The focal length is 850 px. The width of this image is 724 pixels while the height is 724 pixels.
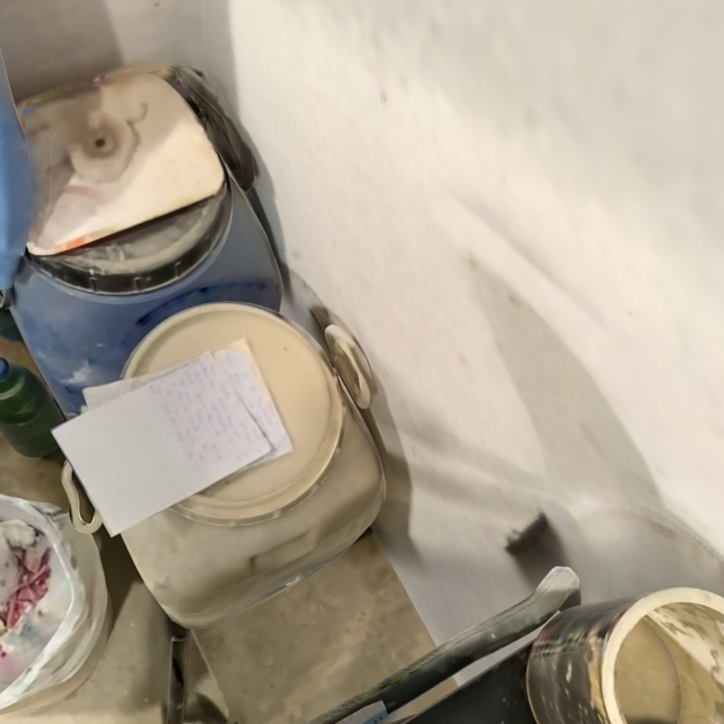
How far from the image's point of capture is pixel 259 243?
3.783ft

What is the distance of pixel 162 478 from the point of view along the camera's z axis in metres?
0.931

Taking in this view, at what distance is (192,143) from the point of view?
41.21 inches

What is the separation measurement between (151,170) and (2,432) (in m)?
0.533

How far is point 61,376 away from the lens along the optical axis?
1109 millimetres

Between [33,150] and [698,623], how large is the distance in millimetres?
871

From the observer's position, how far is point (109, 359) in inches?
42.95

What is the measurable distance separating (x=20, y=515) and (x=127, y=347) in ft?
0.858

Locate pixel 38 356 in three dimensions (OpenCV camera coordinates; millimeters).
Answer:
(-424, -7, 1110)

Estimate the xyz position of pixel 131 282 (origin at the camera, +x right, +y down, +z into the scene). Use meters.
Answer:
(-0.277, -0.095, 1.016)

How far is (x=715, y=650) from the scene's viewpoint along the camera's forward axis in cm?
58.7

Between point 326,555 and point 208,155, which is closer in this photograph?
point 208,155

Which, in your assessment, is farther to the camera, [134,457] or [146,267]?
[146,267]

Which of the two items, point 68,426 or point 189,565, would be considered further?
point 189,565

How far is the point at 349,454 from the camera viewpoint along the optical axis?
1050 millimetres

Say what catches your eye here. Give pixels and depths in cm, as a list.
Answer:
- white paper sheets [124,445]: 93.4 cm
- off-white slab [101,150]: 102.5 cm

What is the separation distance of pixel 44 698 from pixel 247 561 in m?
0.432

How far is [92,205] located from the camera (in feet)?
3.273
